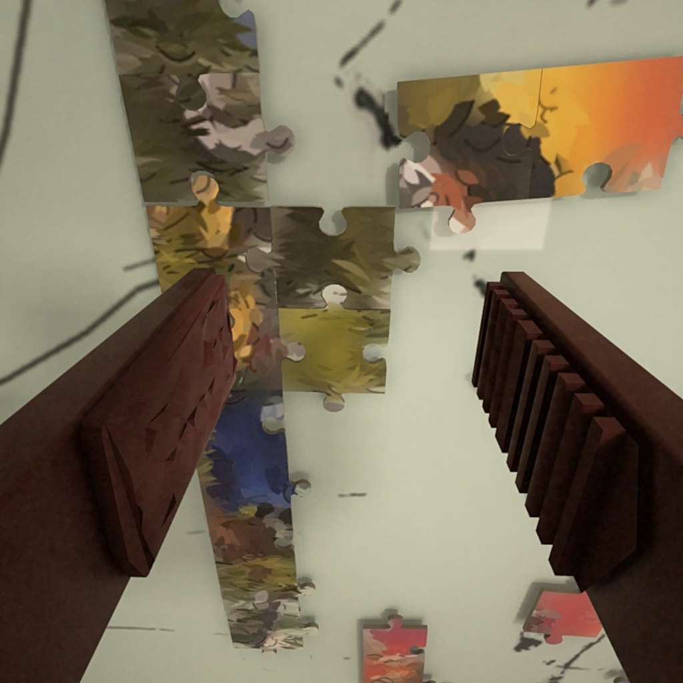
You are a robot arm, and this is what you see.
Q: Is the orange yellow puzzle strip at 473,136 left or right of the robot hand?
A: Right.
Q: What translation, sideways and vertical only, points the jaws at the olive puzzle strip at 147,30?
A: 4.6cm left, then 5.1cm up.
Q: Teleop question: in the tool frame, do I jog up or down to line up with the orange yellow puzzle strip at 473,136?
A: Up.
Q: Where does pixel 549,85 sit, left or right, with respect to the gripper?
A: Right.
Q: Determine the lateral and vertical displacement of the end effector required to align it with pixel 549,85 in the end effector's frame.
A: 4.2cm right, then 4.1cm up.
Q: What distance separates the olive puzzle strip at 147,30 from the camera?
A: ~9.6cm.
